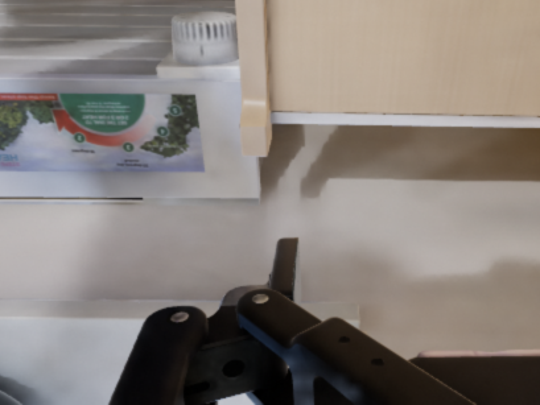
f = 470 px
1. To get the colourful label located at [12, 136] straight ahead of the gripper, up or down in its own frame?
down
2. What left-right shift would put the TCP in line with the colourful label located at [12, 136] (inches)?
left by 12.7
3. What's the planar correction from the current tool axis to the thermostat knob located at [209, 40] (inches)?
left by 5.4, up by 2.6
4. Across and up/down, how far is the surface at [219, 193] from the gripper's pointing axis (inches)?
left by 5.6, down by 3.1
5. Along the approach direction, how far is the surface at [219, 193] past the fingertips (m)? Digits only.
0.284
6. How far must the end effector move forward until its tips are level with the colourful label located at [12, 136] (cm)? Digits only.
26.4
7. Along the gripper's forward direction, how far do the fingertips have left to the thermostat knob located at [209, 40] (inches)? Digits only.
10.4
